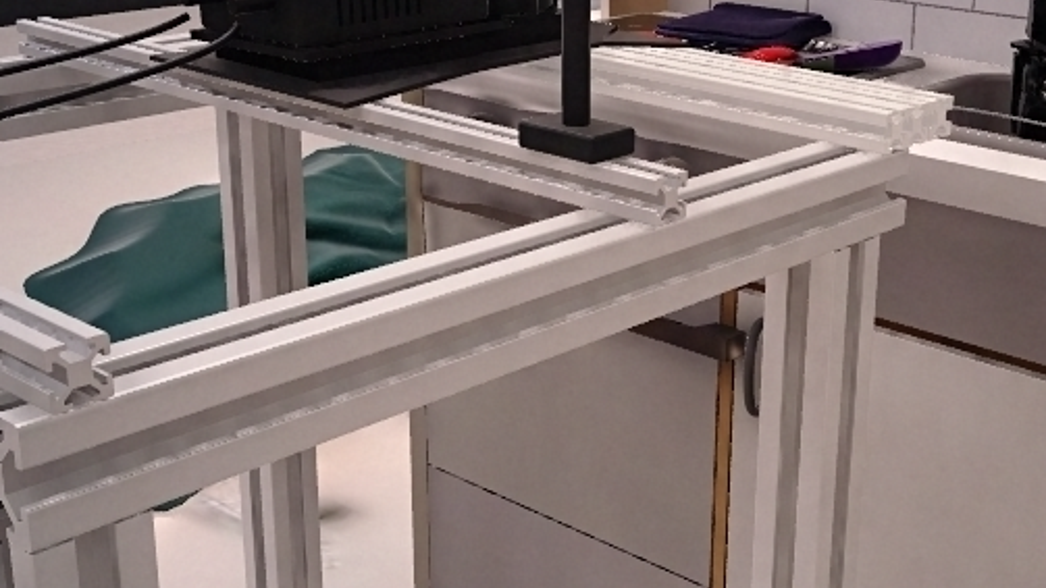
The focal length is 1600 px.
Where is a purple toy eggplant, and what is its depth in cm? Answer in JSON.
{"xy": [830, 63], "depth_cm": 109.0}
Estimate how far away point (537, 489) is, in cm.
118.7
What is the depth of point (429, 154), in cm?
72.2
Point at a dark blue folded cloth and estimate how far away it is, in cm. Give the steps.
Pixel: (728, 19)
Edge pixels: (680, 17), (820, 35)
Apparent size = √((820 - 680)² + (35 - 17)²) = 141 px
Physical size ≈ 11.0 cm
Distance from the camera = focal length · physical size / apparent size = 1600 · 11.0 / 141 = 124.8 cm
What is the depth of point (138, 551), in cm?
48.6
